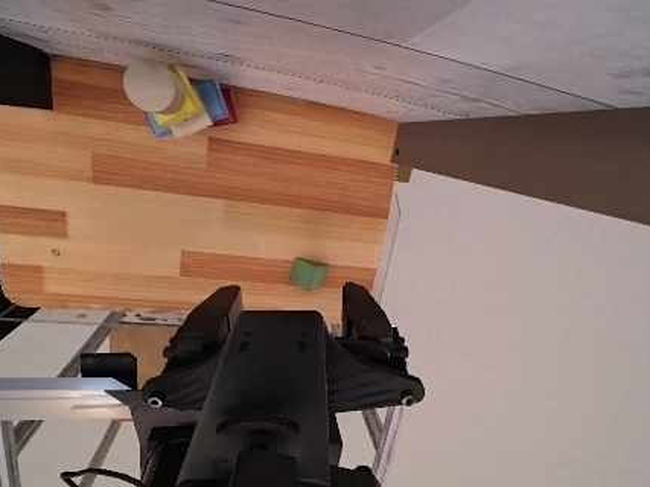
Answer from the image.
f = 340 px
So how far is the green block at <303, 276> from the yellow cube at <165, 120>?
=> roughly 21 centimeters
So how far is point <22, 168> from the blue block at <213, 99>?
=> roughly 20 centimeters
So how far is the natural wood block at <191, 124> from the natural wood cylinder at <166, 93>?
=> roughly 6 centimeters
